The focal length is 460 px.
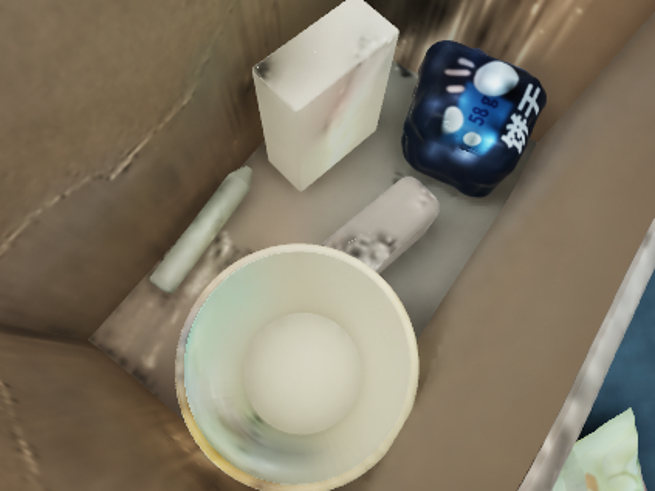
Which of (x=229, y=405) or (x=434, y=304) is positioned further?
(x=434, y=304)

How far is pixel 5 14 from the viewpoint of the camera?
10.1 centimetres

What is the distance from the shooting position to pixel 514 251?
0.453 ft

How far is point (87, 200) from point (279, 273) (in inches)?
2.73

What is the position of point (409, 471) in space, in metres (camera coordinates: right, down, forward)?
(0.018, 0.050, 0.103)

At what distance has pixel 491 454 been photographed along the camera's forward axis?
75mm

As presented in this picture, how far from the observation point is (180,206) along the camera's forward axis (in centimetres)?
21.1

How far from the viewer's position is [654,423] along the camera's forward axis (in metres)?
0.214

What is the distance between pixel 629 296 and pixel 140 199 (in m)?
0.164

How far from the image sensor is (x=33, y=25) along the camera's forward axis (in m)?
0.107

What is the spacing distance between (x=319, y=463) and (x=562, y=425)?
102 millimetres

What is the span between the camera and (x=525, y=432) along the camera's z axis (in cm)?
7.0

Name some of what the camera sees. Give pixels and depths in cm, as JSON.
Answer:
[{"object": "rectangular block", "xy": [336, 93], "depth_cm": 18.3}, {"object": "blue packet", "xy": [476, 130], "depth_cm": 19.9}, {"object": "paper cup", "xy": [318, 366], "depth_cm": 20.8}, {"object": "small rounded block", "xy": [394, 225], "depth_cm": 19.9}, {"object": "stick", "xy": [223, 206], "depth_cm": 22.2}]

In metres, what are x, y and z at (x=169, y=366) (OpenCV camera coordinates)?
(-0.071, 0.054, 0.210)

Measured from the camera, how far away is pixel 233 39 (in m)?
0.170

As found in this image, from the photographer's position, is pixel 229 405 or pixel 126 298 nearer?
pixel 229 405

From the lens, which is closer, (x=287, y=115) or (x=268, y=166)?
(x=287, y=115)

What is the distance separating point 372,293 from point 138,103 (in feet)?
0.324
